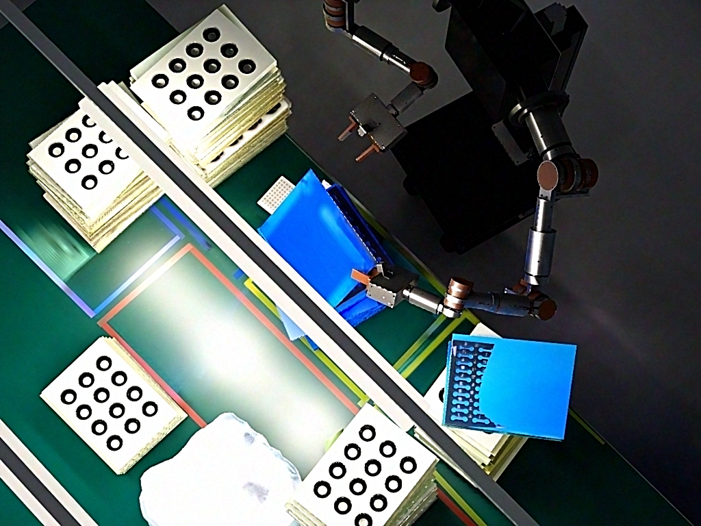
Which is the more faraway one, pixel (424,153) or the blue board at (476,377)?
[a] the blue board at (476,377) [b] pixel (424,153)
b
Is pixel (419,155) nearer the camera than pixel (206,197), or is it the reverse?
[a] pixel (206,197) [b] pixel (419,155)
a
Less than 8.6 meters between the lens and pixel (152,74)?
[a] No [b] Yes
b
